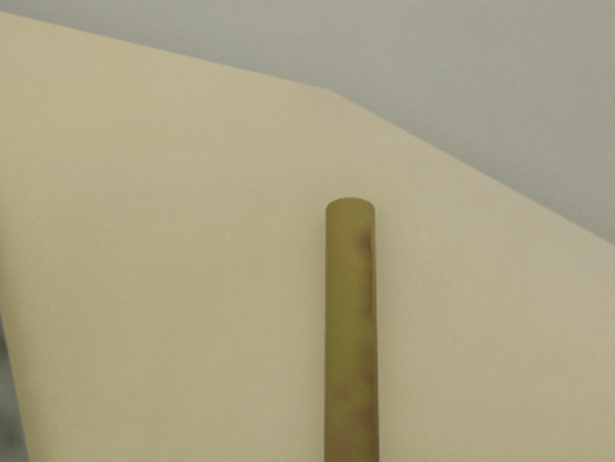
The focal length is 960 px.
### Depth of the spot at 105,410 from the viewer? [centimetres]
12.7 cm

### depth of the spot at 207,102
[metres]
0.148 m

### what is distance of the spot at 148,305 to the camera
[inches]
5.3 in

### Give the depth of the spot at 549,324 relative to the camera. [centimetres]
13.1 cm

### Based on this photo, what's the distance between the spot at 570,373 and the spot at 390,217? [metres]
0.033 m

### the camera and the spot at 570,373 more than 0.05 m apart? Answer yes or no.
yes

